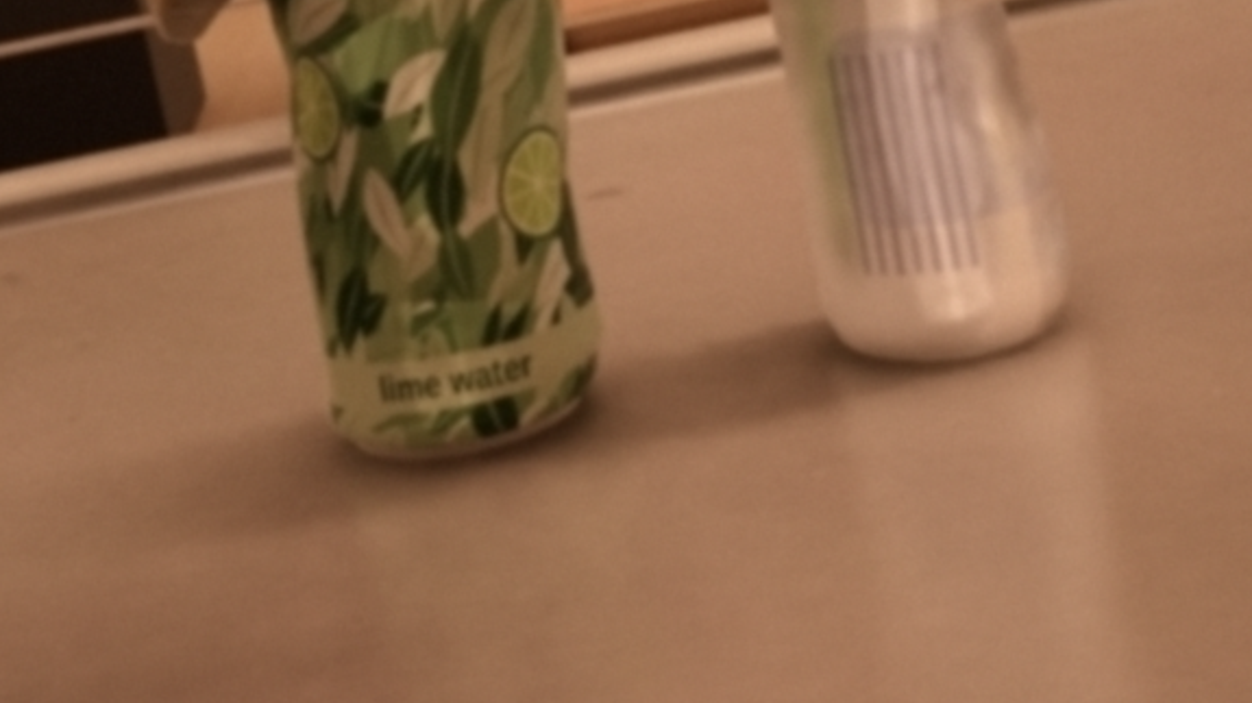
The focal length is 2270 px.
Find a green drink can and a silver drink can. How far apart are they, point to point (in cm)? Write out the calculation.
Green drink can: pixel (423, 51), depth ≈ 46.0 cm
Silver drink can: pixel (974, 270), depth ≈ 47.3 cm
Difference in the image plane ≈ 12.4 cm
Depth difference = 47.3 − 46.0 = 1.3 cm
Distance = √(difference in the image plane² + depth difference²) = √(12.4² + 1.3²) = 12.5 cm
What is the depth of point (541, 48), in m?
0.47
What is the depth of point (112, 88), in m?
1.42
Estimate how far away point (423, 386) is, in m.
0.48
